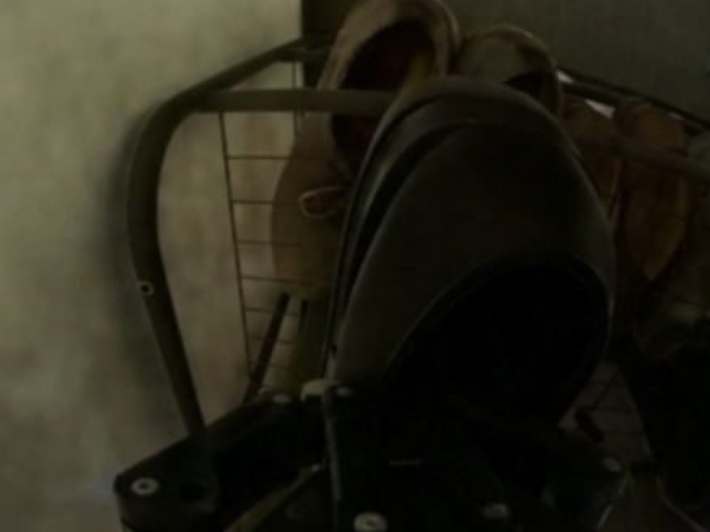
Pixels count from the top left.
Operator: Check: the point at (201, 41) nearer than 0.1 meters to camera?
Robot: no
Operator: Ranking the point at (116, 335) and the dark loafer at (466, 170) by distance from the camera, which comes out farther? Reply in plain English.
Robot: Comparing how far the point at (116, 335) and the dark loafer at (466, 170) are from the camera, the farther is the point at (116, 335).
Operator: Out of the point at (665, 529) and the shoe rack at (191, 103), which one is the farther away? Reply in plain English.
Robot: In this photo, of the point at (665, 529) and the shoe rack at (191, 103), the more distant one is the point at (665, 529).
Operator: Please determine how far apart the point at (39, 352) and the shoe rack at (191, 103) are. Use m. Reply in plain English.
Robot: Measured in 3D, the distance from the point at (39, 352) to the shoe rack at (191, 103) is 0.133 meters.
